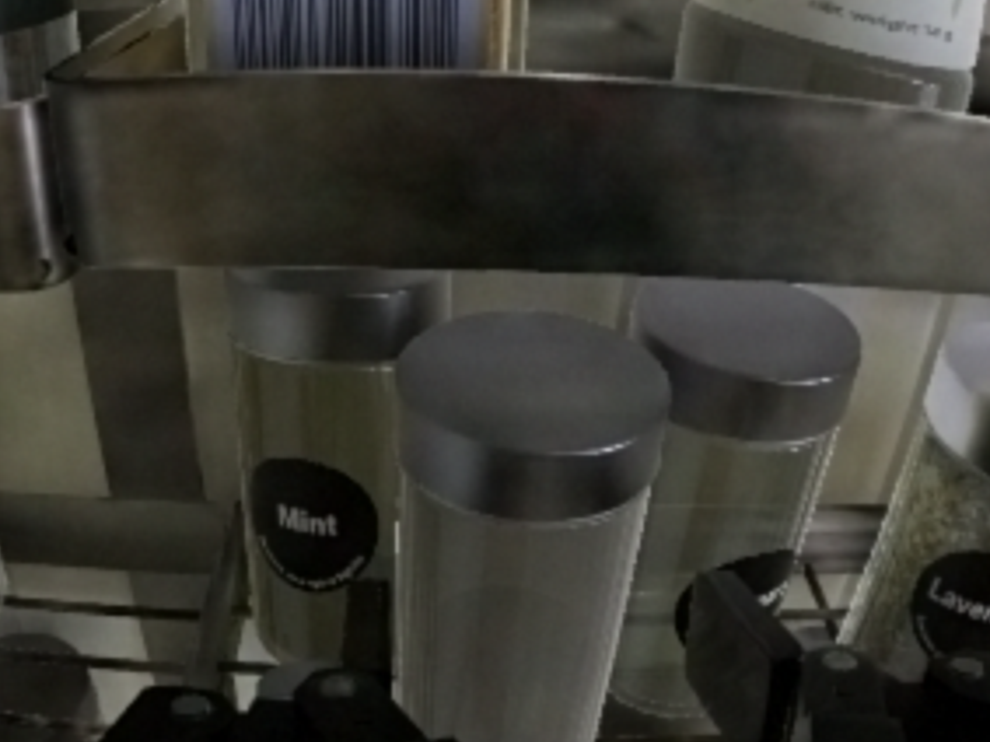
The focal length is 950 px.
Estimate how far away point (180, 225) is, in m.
0.112
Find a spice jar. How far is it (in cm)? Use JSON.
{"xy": [554, 393], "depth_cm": 14.4}
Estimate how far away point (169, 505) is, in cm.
23.9
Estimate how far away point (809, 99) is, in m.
0.101
